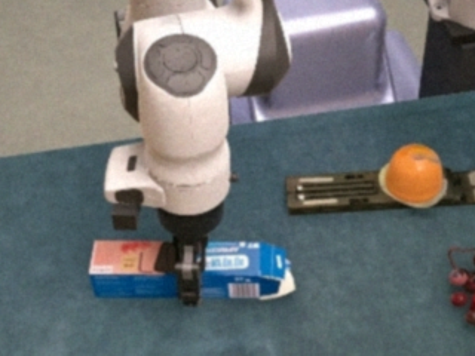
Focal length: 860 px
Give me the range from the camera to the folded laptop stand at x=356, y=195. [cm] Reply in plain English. In this image, the depth of the folded laptop stand at x=356, y=195 is roughly 109.4 cm.
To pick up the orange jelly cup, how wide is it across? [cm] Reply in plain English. Width-wise, the orange jelly cup comes in at 8.1 cm.
